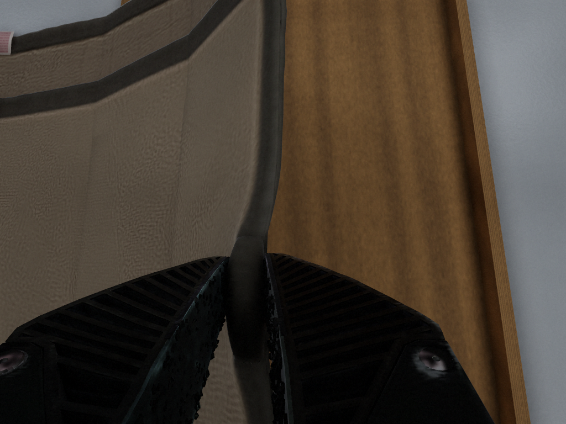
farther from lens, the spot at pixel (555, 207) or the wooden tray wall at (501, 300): the spot at pixel (555, 207)
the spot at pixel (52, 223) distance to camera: 25cm
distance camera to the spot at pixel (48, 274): 24cm
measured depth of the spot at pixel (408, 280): 25cm
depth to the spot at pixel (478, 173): 26cm
